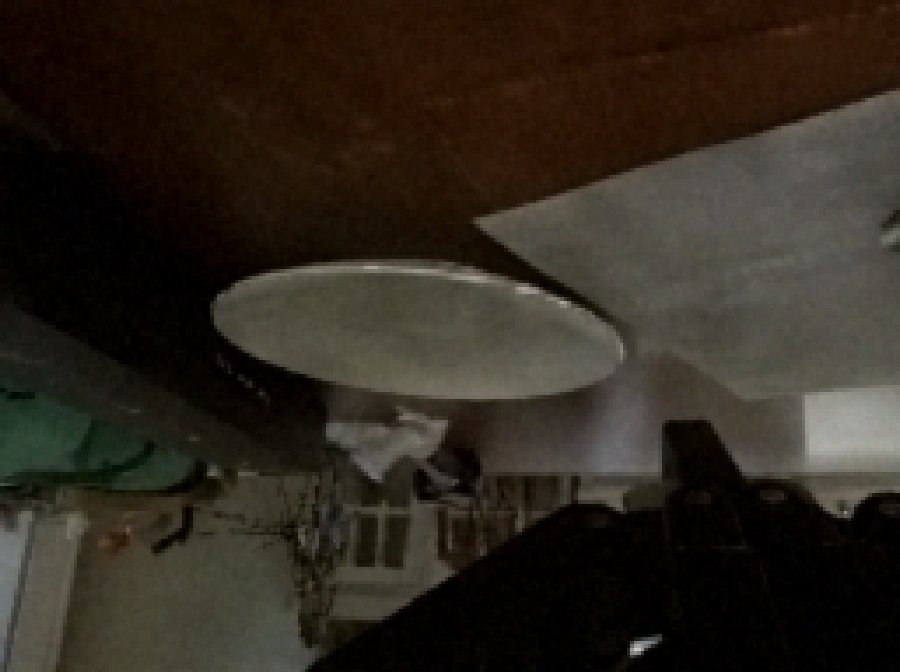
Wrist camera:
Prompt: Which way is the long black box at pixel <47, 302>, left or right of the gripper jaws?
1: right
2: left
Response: 2: left

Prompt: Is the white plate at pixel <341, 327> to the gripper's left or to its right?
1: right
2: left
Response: 2: left

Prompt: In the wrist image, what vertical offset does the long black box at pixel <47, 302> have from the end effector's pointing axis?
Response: Up by 9 mm.

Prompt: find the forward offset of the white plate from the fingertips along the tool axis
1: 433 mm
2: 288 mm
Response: 2: 288 mm

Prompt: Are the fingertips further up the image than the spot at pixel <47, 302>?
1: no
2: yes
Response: 1: no

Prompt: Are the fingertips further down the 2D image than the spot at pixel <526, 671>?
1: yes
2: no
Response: 2: no

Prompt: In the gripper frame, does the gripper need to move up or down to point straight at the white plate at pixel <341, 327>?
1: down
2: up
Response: 1: down

